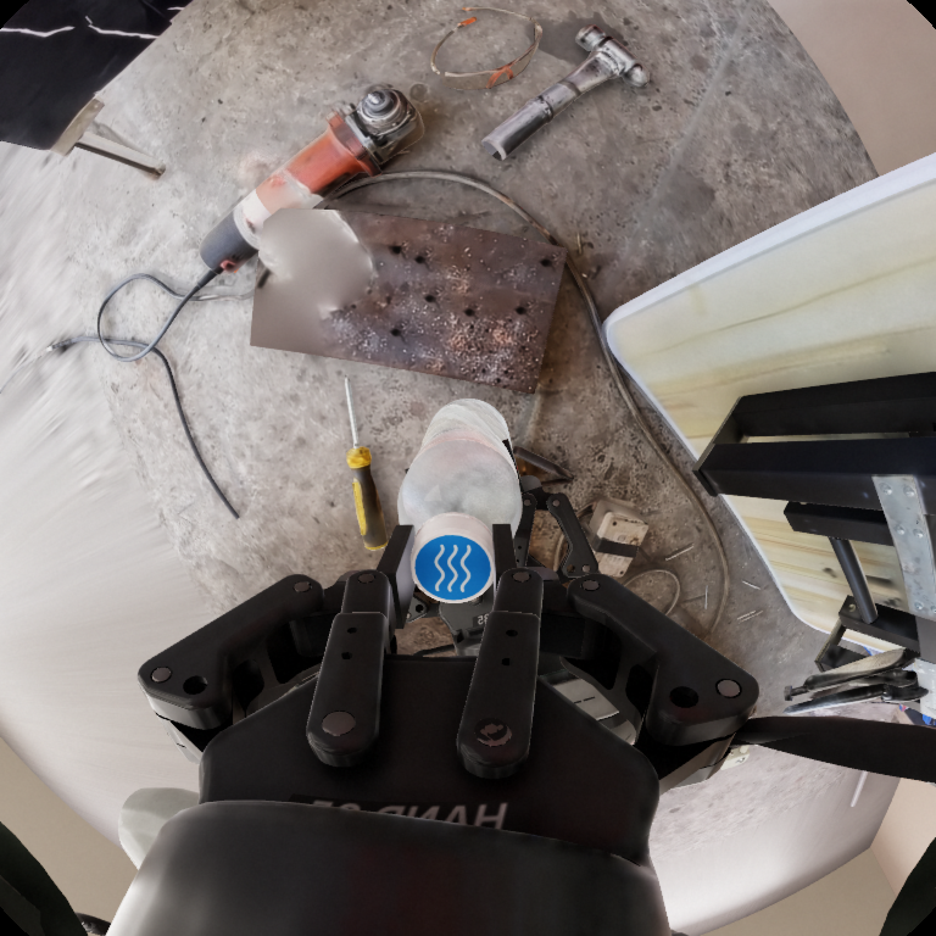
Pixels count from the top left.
Distance from the jaw tips to the orange angle grinder at [391, 126] along the approach axis? -> Around 26.5cm.
Check the distance from my fingertips to the silver hammer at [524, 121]. -> Around 43.8cm.
Starting from the current fingertip position, how should the arm move in the gripper frame to reach the dark brown block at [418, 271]? -> Left: 5.1cm; up: 14.1cm; forward: 27.8cm.
How far sideways must you move the gripper to be aligned with the orange angle grinder at [391, 126]? -> Left: 7.8cm.
Identify whether the yellow handled screwdriver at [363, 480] is left or right of the gripper in the image. -> Left.
41cm forward along the gripper axis — would that still leave it short of the yellow handled screwdriver? -> No.
